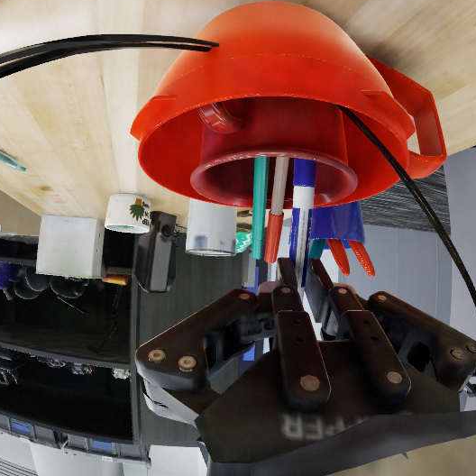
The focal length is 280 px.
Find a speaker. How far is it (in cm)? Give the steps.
Pixel: (160, 242)
Edges: (149, 292), (160, 211)
Size in the image = sqrt((160 - 149)^2 + (292 - 211)^2) = 82 px
Real size: about 17.0 cm
Depth = focal length * real size / size in the image = 280 * 17.0 / 82 = 58.0 cm
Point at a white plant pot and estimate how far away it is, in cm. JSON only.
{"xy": [131, 205], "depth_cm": 44.2}
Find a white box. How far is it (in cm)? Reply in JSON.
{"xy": [55, 255], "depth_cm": 61.6}
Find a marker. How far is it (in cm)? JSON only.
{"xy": [299, 242], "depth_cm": 15.4}
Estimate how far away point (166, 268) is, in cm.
59.6
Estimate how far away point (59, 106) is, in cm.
19.2
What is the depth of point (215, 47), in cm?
8.5
